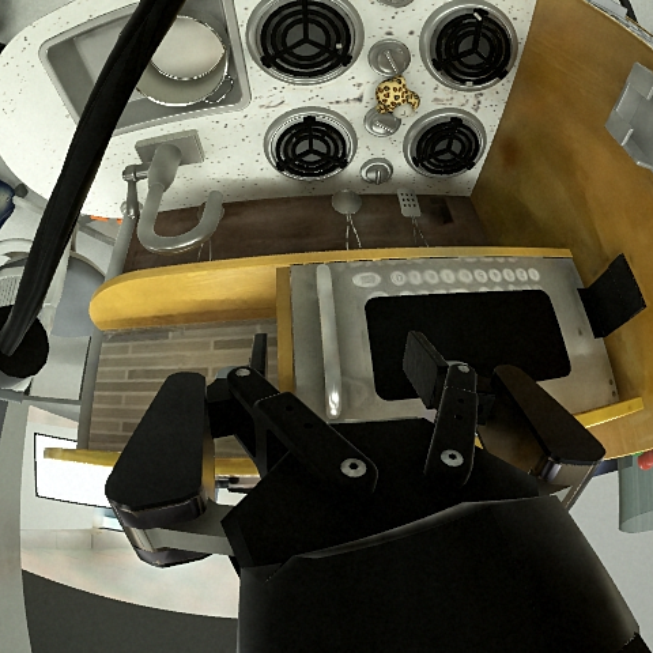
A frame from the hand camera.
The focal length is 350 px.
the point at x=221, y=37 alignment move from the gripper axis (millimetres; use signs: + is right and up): [-95, 264]
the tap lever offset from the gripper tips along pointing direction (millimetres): 307
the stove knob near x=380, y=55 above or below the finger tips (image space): above
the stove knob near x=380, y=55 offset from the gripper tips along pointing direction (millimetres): 242
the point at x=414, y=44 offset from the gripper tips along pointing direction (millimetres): 238
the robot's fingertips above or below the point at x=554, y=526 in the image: above
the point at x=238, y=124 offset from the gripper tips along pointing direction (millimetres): 330
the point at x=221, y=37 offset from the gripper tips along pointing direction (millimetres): 249
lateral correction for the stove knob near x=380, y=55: right
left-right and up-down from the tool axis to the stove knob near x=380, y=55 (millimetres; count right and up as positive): [88, 243]
